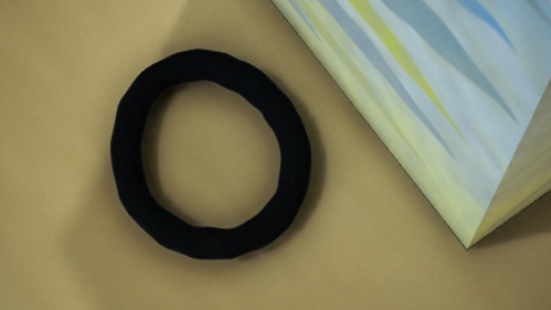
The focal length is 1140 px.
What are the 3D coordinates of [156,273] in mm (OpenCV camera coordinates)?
(-29, 29, 280)

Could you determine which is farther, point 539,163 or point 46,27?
point 46,27

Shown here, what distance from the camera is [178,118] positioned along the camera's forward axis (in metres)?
0.29

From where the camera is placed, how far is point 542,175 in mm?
253

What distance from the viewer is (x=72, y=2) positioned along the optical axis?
0.31m

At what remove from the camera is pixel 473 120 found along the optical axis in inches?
8.52

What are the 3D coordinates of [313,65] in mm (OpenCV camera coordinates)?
(10, -23, 296)

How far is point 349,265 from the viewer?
279 mm

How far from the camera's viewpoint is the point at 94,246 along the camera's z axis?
0.930ft

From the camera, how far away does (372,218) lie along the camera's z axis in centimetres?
28.2

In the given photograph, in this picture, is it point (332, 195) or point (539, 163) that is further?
point (332, 195)

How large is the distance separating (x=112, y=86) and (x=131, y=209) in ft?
0.12

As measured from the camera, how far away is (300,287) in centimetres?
27.8

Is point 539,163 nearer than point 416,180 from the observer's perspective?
Yes

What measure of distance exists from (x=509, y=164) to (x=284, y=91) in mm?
93

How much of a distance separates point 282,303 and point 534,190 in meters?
0.07

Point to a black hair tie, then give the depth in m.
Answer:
(167,230), 0.275 m

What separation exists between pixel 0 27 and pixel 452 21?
0.15 meters
